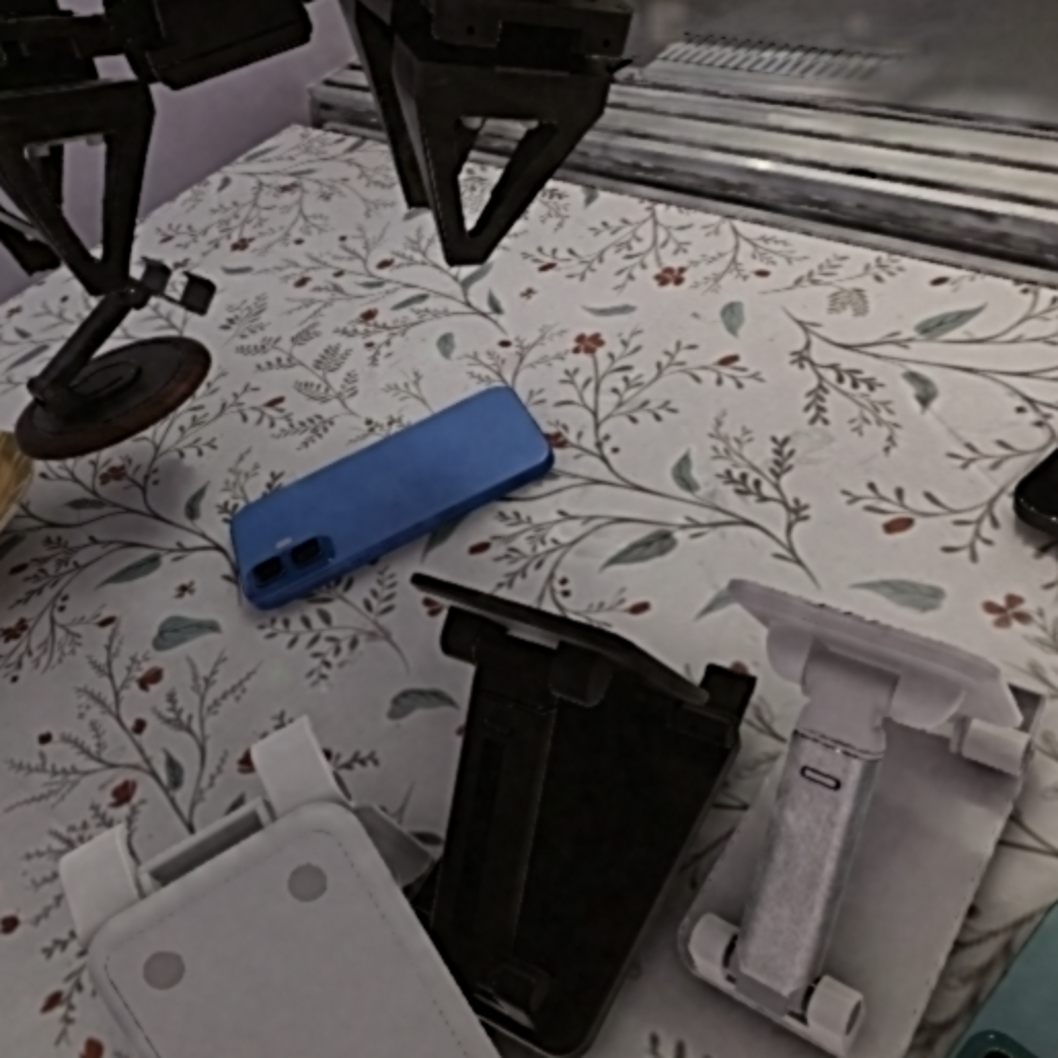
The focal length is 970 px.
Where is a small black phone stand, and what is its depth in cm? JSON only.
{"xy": [555, 814], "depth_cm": 30.7}
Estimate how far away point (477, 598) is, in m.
0.248
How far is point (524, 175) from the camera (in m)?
0.343
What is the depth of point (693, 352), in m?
0.465
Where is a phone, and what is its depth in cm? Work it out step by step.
Position in the image: (333, 526)
Opposite edges: (238, 568), (534, 420)
Span in the image = √((534 - 238)² + (568 - 420)²) = 331 px
True span ≈ 14.7 cm
Distance = focal length × true span / span in the image = 970 × 14.7 / 331 = 43.1 cm
